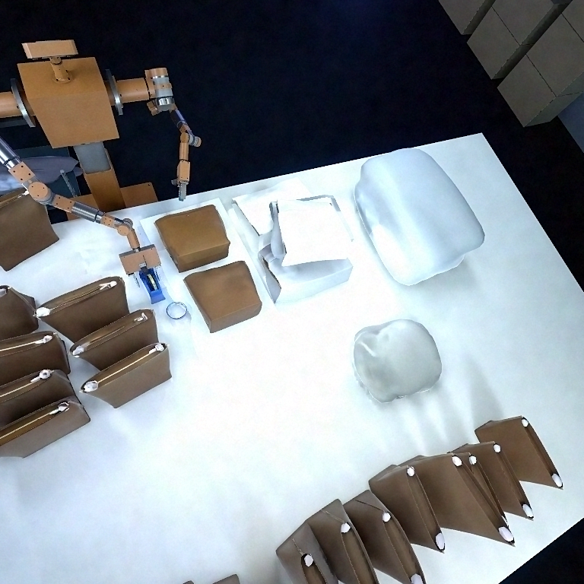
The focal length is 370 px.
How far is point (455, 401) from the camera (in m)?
1.996
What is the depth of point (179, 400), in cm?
168.8
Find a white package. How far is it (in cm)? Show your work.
Location: (302, 238)
Edges: (280, 232), (344, 226)
Apparent size = √((344 - 280)² + (232 - 226)²) = 64 px
Actual size ≈ 31.5 cm
Distance = focal length · actual size / apparent size = 370 · 31.5 / 64 = 182.1 cm
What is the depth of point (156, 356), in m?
1.454
